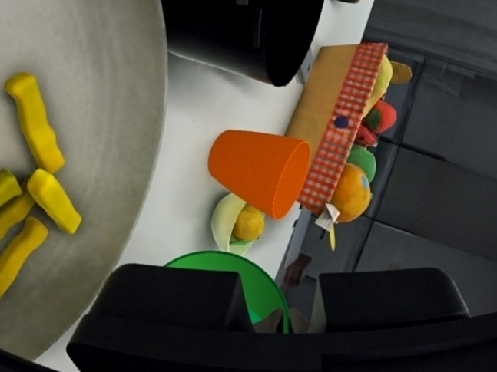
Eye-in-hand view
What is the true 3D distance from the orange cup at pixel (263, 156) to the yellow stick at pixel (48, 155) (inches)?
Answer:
7.0 inches.
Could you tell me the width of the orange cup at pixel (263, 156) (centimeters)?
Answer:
6.5 centimeters.
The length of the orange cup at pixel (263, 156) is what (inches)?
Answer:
4.0 inches.
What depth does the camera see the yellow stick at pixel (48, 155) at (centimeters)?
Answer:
13.9 centimeters.
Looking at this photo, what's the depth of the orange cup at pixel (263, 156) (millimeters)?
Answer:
288 millimeters.
